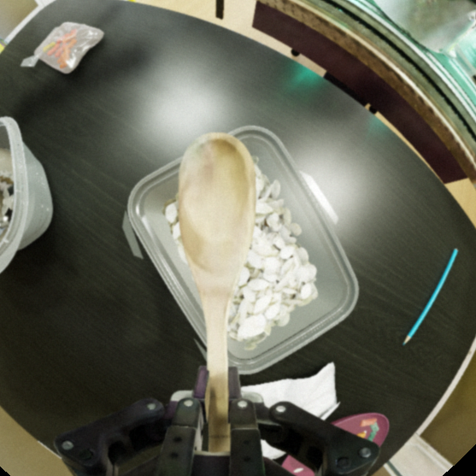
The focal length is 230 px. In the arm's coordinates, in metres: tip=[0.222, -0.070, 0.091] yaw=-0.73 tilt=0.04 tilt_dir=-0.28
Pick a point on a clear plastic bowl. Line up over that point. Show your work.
Clear plastic bowl: pixel (25, 220)
Going straight down, the gripper lands at: (218, 358)
Error right in the image ≈ -0.173 m
Error up in the image ≈ 0.107 m
Image right, in the arm's axes = (cos(yaw), sin(yaw)) = (cos(-0.73), sin(-0.73)) = (0.745, -0.667)
Image up, in the arm's axes = (-sin(yaw), cos(yaw)) = (0.667, 0.745)
Move = error right · image right + error up · image up = -0.173 · (0.745, -0.667) + 0.107 · (0.667, 0.745) = (-0.058, 0.195) m
Goal = tip + move = (0.222, -0.070) + (-0.058, 0.195) = (0.164, 0.125) m
Length of the move = √((-0.058)² + 0.195²) = 0.203 m
Lined up already (within 0.02 m)? 0.203 ≥ 0.02, so no
